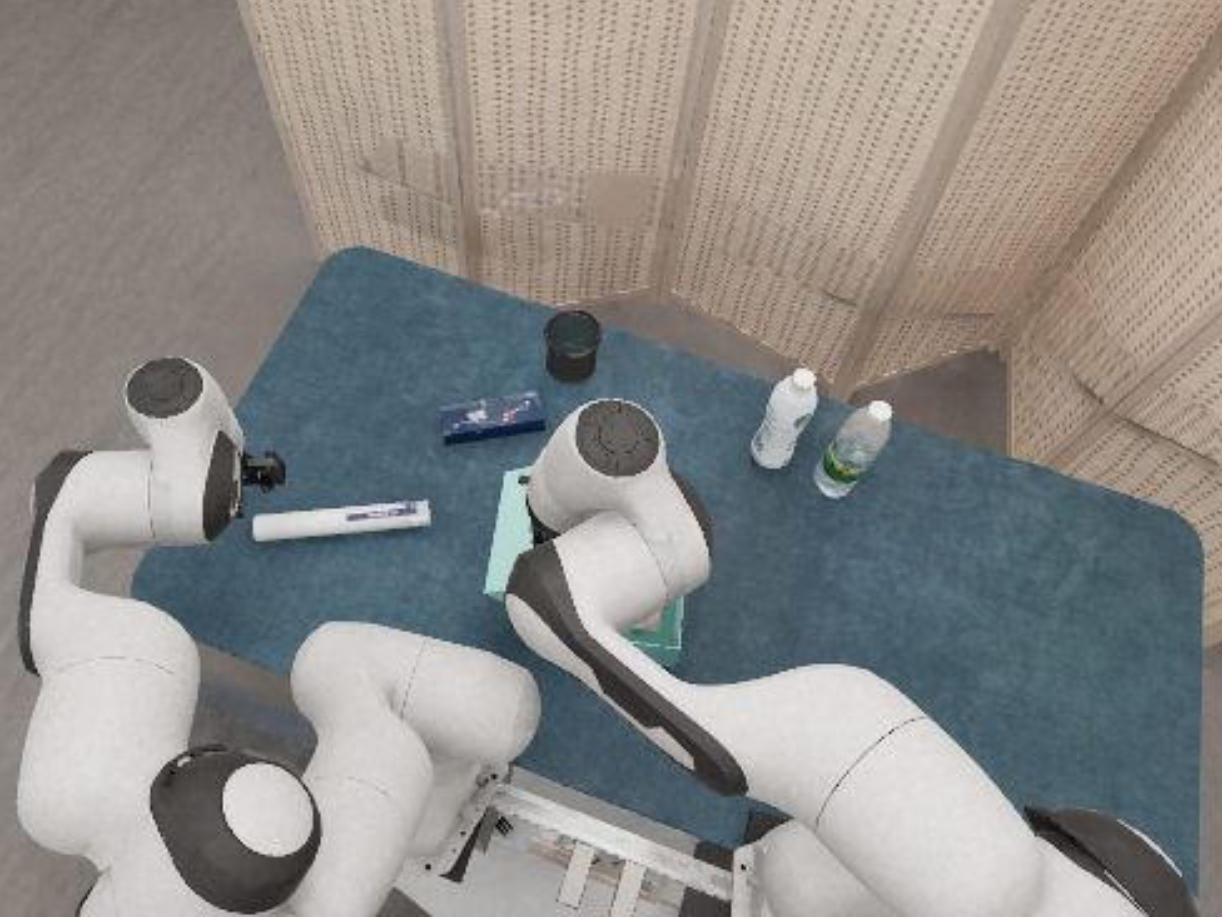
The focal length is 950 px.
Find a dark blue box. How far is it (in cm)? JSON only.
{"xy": [507, 409], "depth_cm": 148.8}
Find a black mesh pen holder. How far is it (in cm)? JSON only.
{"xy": [567, 347], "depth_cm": 159.3}
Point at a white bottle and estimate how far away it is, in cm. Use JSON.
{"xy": [797, 404], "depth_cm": 133.9}
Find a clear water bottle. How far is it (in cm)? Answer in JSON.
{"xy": [867, 442], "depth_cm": 132.8}
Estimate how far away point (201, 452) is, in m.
0.914
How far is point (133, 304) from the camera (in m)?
2.452
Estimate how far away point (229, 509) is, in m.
0.932
